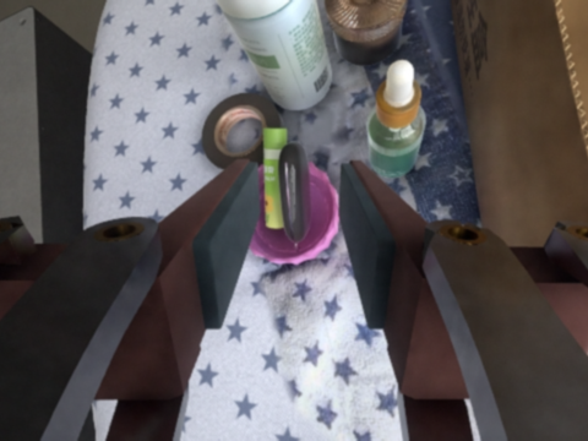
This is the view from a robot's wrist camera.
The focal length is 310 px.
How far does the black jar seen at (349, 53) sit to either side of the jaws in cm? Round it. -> Roughly 3 cm right for the black jar seen at (349, 53).
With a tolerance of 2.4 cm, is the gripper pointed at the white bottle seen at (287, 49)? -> Nope
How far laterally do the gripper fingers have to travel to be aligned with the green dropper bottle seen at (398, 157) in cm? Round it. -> Best guess: 5 cm right.
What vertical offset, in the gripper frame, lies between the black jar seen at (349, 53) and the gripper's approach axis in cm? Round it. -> Target offset 5 cm up.
